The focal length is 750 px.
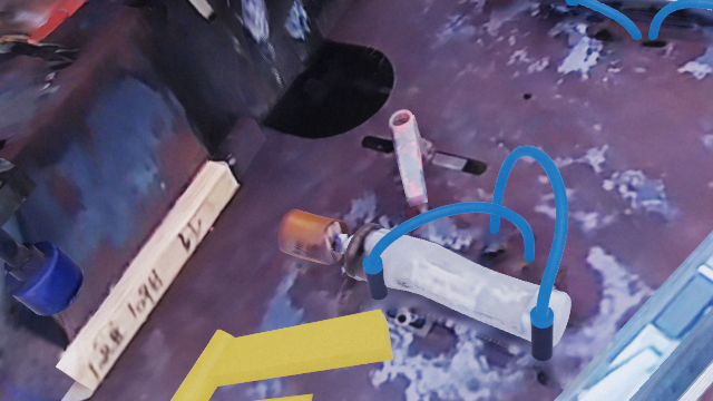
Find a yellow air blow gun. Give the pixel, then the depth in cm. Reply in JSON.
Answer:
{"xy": [361, 335], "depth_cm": 43.2}

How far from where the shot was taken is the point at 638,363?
0.352m

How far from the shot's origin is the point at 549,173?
0.376 m

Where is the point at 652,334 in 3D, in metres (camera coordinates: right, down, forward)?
(0.140, 0.064, 0.358)

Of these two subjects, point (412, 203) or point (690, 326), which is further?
point (412, 203)

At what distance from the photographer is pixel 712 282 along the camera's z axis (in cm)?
36.4

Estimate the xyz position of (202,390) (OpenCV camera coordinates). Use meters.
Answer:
(-0.091, 0.112, 0.445)

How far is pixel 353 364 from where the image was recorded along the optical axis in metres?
0.439

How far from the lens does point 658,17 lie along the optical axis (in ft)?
1.644

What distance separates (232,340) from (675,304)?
250 mm

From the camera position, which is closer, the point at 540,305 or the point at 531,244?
the point at 540,305

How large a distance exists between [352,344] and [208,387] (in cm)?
9.2

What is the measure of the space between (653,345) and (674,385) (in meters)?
0.020

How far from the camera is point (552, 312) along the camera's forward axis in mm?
373

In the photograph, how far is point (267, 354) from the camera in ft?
1.455

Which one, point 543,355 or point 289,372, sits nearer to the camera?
point 543,355

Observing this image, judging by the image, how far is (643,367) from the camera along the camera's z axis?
0.350 meters

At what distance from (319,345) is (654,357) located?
18.2 centimetres
